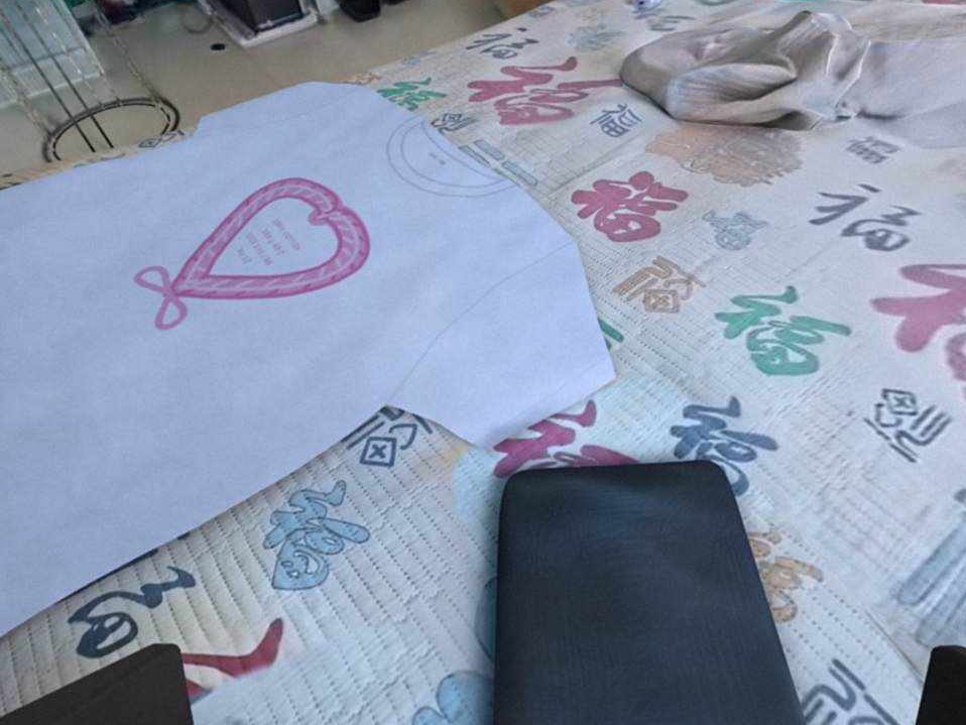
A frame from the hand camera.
- the surface at column 392, row 557 distance from fingertips: 15 inches
- left or right from the fingertips to the surface at column 388, row 439: left
- lateral move to align with the surface at column 483, row 574: 1 inch left
- the surface at column 388, row 439 along-axis offset from fingertips: 15 inches
